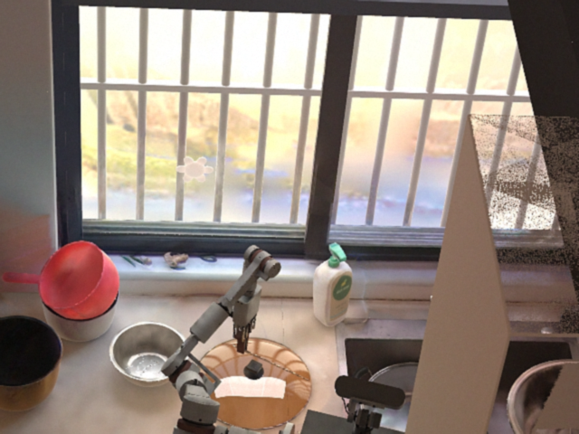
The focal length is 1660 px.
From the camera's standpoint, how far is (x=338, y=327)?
4.56 m

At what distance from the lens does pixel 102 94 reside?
4364mm

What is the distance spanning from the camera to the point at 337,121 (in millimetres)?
4294

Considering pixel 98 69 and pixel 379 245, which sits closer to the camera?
pixel 98 69

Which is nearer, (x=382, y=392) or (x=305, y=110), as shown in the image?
(x=382, y=392)

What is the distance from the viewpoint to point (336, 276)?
4.43m

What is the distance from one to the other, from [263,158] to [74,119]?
57.4 cm

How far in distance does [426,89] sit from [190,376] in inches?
40.72

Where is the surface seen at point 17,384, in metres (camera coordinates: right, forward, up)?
(-0.680, 4.150, -0.420)

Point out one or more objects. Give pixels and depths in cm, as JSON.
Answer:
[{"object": "window", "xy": [103, 230], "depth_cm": 458.5}, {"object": "pink plastic container", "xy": [73, 292], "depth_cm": 449.1}, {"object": "white dish soap bottle", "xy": [327, 287], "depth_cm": 443.9}]

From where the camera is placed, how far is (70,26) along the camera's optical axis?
4.04m

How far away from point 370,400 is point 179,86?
117.5cm

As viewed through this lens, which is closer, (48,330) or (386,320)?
(48,330)

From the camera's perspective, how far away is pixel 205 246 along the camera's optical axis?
180.76 inches

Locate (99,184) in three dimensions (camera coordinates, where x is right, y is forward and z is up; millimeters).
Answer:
(-524, 4589, 89)

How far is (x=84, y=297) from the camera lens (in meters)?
4.46

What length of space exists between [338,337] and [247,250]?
0.48 m

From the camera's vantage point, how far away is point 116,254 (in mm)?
4588
